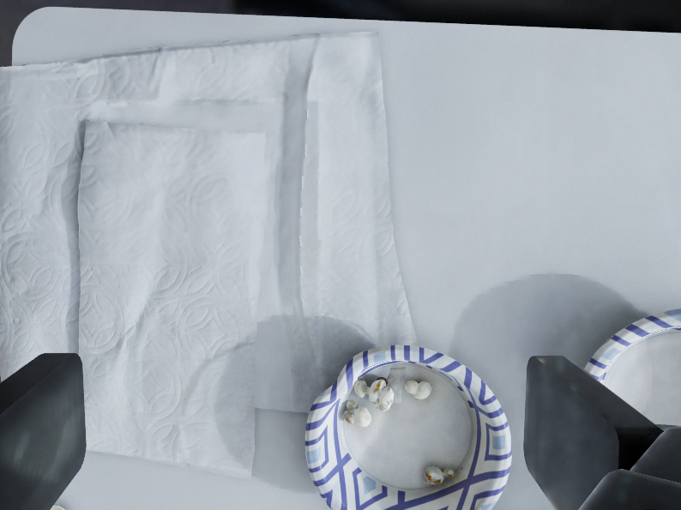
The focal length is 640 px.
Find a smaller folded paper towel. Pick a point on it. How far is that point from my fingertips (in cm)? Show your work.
Where the fingertips would meet: pixel (302, 385), depth ≈ 13.1 cm
Smaller folded paper towel: pixel (156, 326), depth ≈ 52.4 cm
Forward = object depth - fingertip depth = 52.4 - 13.1 = 39.3 cm
Right of the fingertips ≈ -12.9 cm
Down from the fingertips ≈ 4.4 cm
Distance = sqrt(forward^2 + right^2 + down^2) = sqrt(39.3^2 + (-12.9)^2 + 4.4^2) = 41.6 cm
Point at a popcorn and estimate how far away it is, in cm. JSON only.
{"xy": [378, 387], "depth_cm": 48.1}
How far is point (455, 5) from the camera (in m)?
1.159
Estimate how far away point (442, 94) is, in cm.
46.7
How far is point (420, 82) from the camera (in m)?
0.469
